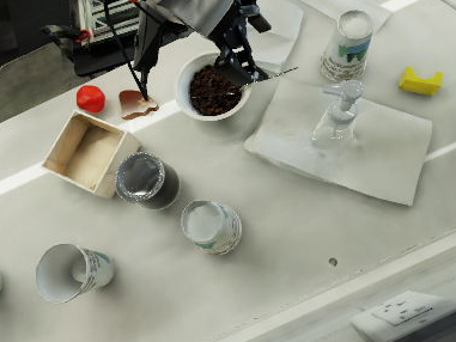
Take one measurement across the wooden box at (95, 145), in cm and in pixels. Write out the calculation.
True size ≈ 13.3 cm
Endpoints: (75, 185), (107, 122)
Apparent size = sqrt((107 - 75)^2 + (185 - 122)^2) = 71 px
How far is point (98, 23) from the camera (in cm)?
85.9
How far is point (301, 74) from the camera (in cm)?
65.3
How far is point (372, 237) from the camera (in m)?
0.54
